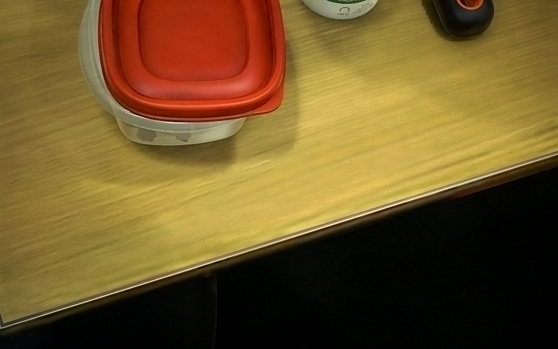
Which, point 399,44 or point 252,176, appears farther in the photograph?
point 399,44

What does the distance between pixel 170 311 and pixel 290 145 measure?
25.9 cm

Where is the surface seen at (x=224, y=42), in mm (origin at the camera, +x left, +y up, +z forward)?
(34, 81, 876)

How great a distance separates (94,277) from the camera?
87.9 cm

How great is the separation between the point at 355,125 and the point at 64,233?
0.674 ft

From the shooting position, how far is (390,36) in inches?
38.85

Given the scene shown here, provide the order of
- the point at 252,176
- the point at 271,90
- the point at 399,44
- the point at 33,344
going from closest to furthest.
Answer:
the point at 271,90, the point at 252,176, the point at 399,44, the point at 33,344

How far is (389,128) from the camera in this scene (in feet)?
3.118

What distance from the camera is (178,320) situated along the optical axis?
44.79 inches

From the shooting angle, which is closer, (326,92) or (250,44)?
(250,44)

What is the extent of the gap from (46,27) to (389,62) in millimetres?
234

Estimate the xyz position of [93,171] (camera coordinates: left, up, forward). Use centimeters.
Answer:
(11.9, 0.2, 91.5)

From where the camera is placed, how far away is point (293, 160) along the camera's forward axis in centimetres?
93.2

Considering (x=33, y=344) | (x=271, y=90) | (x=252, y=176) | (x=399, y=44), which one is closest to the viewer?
(x=271, y=90)

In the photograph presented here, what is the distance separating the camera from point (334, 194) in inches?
36.31

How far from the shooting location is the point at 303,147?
0.937m

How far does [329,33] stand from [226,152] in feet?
0.393

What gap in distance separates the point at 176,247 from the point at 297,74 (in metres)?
0.153

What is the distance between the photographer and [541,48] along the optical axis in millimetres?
993

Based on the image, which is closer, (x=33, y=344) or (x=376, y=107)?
(x=376, y=107)

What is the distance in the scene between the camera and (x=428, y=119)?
3.138 feet

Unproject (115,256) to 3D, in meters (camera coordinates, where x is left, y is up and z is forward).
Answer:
(0.101, -0.051, 0.887)

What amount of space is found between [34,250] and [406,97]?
0.880 feet
